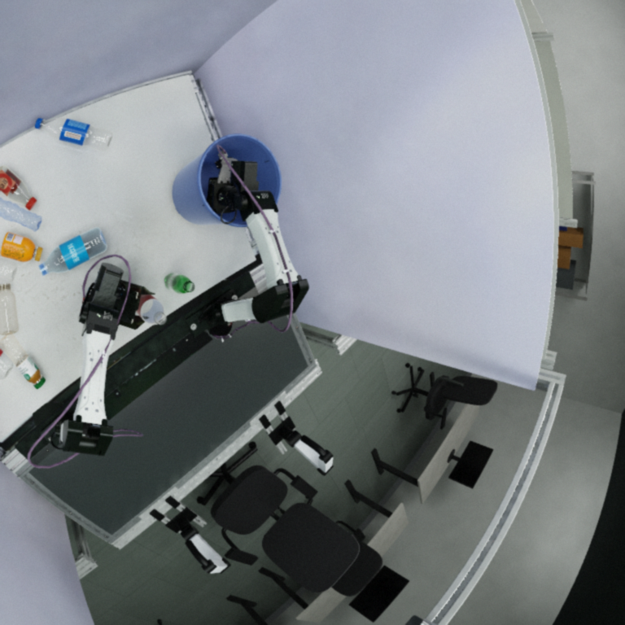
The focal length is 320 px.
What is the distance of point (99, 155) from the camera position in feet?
2.26

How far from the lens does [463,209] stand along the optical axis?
58.2 cm

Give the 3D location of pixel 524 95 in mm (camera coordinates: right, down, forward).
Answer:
(350, -359, 361)

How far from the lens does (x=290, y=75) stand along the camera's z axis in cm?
64.4

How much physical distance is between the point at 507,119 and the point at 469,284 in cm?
37.8

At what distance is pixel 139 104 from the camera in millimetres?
719

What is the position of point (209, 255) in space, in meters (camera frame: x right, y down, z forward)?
(-0.337, -0.188, 1.000)

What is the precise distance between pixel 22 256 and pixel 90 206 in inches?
9.49

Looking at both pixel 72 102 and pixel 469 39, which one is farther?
pixel 72 102

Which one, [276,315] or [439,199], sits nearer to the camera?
[439,199]

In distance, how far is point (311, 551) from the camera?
5.135 feet

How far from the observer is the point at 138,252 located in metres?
0.84

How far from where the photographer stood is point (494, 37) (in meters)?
0.33

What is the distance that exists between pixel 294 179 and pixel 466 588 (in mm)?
1047

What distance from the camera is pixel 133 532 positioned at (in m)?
0.92

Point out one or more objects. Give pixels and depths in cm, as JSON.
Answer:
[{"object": "clear plastic bottle", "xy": [81, 243], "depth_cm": 66.0}, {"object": "drink container", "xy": [16, 187], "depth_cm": 51.0}, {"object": "green plastic bottle", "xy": [181, 280], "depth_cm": 81.9}, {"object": "orange plastic bottle", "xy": [12, 250], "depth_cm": 53.5}]

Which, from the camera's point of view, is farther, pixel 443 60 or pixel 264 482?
pixel 264 482

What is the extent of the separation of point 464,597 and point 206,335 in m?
1.01
